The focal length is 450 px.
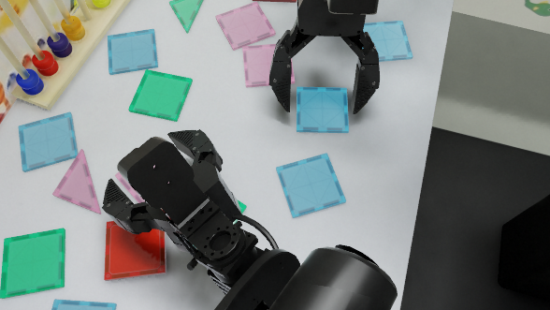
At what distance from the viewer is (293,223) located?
58.9 centimetres

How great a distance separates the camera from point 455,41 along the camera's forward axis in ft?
5.474

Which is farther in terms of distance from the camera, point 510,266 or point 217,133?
point 510,266

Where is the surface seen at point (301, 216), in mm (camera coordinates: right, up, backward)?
(35, -81, -593)

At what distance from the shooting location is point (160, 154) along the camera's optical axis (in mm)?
378

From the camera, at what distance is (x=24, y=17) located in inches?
25.46

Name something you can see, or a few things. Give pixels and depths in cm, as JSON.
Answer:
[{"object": "blue square tile", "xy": [311, 117], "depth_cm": 65.3}, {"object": "wooden bead rack", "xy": [81, 50], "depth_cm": 70.0}, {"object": "green triangle tile", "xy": [182, 7], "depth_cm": 74.6}, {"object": "pink triangle tile", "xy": [84, 194], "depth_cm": 60.1}]

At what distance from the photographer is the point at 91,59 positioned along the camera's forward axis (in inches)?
27.78

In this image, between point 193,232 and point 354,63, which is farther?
point 354,63

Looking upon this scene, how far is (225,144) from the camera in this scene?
640 millimetres

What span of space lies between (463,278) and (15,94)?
0.930 meters

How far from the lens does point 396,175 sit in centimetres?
61.9

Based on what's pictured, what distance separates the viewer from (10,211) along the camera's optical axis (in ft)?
1.959

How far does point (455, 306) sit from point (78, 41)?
891 millimetres

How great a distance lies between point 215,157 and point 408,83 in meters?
0.337

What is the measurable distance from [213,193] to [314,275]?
153 millimetres

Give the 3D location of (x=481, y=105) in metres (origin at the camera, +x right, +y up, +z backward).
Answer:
(0.706, 0.170, -1.548)

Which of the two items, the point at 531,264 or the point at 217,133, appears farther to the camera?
the point at 531,264
